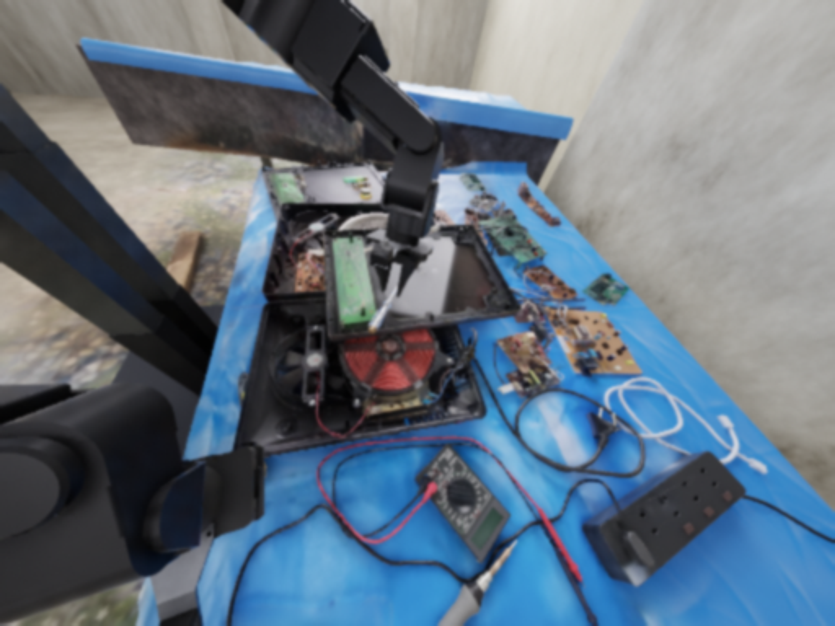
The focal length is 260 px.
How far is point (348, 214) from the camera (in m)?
0.724
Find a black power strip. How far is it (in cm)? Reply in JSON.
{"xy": [646, 540], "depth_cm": 34.3}
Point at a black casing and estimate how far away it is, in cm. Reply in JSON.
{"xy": [478, 292], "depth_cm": 54.3}
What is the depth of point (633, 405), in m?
0.508
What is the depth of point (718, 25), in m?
0.675
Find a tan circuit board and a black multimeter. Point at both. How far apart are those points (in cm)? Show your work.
Tan circuit board: at (597, 348), depth ≈ 57.7 cm
Black multimeter: at (472, 517), depth ≈ 34.6 cm
Offset in the image plane ≈ 38.6 cm
Depth offset = 57.7 - 34.6 = 23.1 cm
Total distance = sqrt(offset in the image plane^2 + depth offset^2) = sqrt(38.6^2 + 23.1^2) = 45.0 cm
